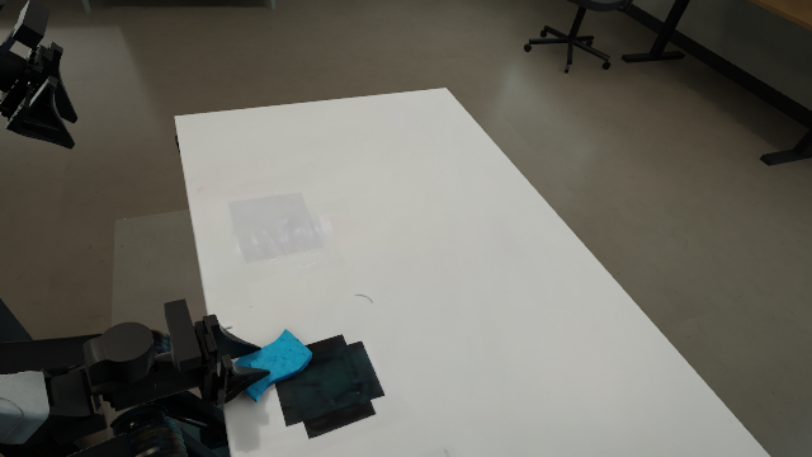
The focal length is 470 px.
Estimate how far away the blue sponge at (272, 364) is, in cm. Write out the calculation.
Physical size ≈ 6.4 cm
Endpoints: (261, 347), (283, 379)
Size in pixels = sqrt((283 - 261)^2 + (379 - 347)^2) = 39 px
Depth = focal length * physical size / size in pixels = 470 * 6.4 / 39 = 77.1 cm
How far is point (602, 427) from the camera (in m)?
0.756
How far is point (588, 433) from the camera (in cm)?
74.6
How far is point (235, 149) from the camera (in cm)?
113.5
